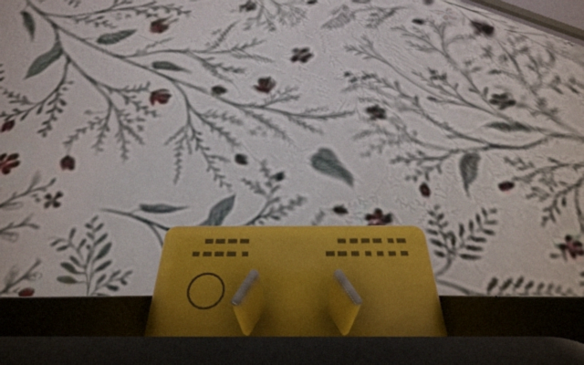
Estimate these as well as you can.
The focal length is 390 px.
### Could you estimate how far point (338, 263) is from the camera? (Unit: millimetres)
82 mm

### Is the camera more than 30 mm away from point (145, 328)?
Yep

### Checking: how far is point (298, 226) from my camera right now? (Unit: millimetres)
88 mm

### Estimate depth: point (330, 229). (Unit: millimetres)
87 mm

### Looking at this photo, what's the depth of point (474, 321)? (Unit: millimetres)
66 mm

